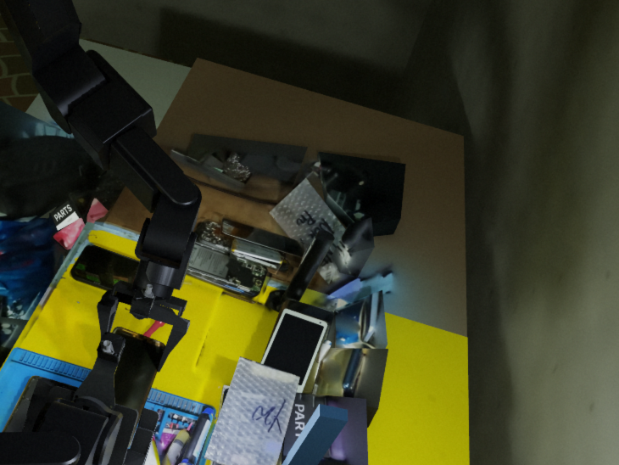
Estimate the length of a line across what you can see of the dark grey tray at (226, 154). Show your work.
True size ≈ 23.4 cm
Opposite edges: (187, 156), (299, 169)
Apparent size = √((299 − 187)² + (169 − 156)²) = 113 px
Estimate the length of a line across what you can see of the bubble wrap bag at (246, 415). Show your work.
True size ≈ 9.3 cm
Opposite edges: (222, 407), (286, 429)
Apparent size = √((286 − 222)² + (429 − 407)²) = 68 px
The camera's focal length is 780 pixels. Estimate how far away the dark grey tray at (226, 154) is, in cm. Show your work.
Distance from the camera = focal length × true size / apparent size = 780 × 23.4 / 113 = 161.5 cm
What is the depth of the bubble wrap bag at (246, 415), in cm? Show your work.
Distance from the camera = focal length × true size / apparent size = 780 × 9.3 / 68 = 106.7 cm
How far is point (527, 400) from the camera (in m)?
1.204
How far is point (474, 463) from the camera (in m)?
1.351
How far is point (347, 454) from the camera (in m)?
1.057
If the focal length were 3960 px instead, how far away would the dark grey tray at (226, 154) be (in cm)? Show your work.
Distance from the camera = focal length × true size / apparent size = 3960 × 23.4 / 113 = 820.0 cm
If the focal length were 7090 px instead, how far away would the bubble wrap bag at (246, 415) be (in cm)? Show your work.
Distance from the camera = focal length × true size / apparent size = 7090 × 9.3 / 68 = 969.7 cm
